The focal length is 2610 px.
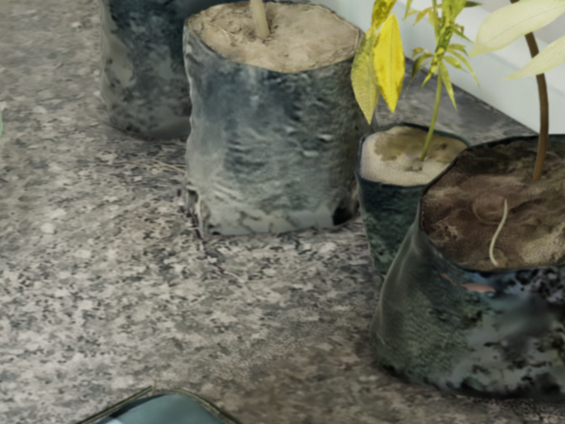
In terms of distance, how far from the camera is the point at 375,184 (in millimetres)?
1493

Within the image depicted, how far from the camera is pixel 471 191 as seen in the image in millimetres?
1432

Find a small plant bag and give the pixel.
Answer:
(393, 183)

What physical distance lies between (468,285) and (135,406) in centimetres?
18.8

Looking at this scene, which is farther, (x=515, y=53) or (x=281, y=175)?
(x=515, y=53)

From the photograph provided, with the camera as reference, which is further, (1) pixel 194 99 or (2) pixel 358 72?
(1) pixel 194 99

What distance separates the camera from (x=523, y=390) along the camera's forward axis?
143.0 cm

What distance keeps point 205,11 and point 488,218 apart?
283 mm

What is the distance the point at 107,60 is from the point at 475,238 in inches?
15.07

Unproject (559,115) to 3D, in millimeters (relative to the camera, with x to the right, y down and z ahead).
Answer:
(175, -61, 1649)

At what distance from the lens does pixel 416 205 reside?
149.1 centimetres

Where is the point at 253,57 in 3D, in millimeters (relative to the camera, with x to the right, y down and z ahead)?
(-17, -92, 1550)

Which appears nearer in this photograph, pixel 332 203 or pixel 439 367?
pixel 439 367

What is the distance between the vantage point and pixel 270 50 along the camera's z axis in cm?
155.7

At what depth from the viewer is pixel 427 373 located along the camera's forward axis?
1441 mm

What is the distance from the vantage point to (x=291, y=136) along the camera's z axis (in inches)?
61.22

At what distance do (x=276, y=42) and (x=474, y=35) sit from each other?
0.620 feet

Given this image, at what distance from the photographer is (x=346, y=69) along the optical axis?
1545 mm
